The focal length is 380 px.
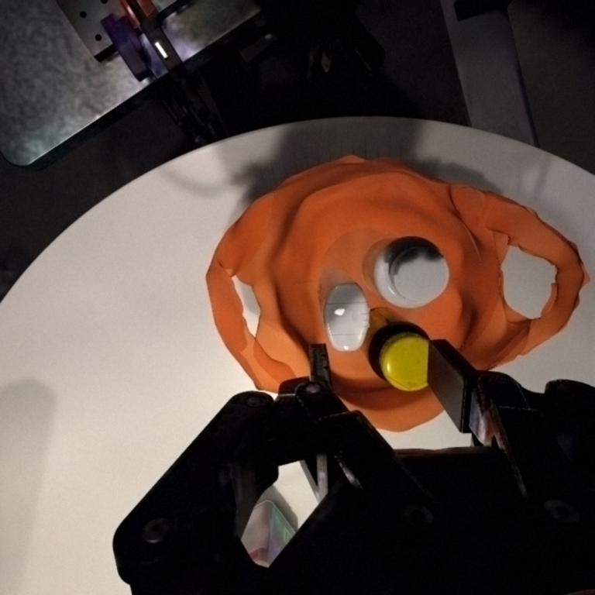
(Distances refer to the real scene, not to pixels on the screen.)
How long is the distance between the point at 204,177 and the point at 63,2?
23.3 centimetres

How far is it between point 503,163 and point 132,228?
35.3 cm

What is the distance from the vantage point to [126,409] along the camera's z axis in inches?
15.18

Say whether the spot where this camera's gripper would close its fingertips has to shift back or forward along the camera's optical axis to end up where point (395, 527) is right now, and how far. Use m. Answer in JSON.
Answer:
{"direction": "back", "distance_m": 0.104}

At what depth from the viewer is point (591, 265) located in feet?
1.200

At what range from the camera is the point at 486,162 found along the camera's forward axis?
13.95 inches

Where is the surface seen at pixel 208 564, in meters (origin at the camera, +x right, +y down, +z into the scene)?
(-0.018, 0.054, 0.078)

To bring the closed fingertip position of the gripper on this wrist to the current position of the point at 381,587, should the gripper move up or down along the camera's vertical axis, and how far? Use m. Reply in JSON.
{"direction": "down", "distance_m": 0.019}

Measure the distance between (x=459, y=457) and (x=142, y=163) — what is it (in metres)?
1.507

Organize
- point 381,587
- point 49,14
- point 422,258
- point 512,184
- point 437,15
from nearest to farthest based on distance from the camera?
point 381,587
point 422,258
point 512,184
point 49,14
point 437,15

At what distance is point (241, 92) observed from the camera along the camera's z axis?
81.9cm

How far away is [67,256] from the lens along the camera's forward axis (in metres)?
0.367

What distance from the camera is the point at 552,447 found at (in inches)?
3.30

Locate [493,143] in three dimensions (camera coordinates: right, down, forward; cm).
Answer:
(18.1, -14.2, 35.2)

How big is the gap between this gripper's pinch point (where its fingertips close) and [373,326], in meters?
0.146

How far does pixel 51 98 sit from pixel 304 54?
46.48 inches

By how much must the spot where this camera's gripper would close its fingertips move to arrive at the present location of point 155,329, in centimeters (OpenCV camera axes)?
(-17.4, 0.3, 20.6)

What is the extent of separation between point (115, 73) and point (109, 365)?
0.994 feet

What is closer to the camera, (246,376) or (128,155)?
(246,376)

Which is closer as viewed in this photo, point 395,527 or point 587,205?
point 395,527

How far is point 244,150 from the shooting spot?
1.161 feet

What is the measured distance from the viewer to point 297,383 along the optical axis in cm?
13.5

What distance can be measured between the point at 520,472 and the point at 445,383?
0.070 m

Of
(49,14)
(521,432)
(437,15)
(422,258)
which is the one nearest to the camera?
(521,432)

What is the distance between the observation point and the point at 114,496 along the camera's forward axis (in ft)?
1.304

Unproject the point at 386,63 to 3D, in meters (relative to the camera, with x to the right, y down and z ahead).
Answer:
(0.318, -0.833, 1.356)
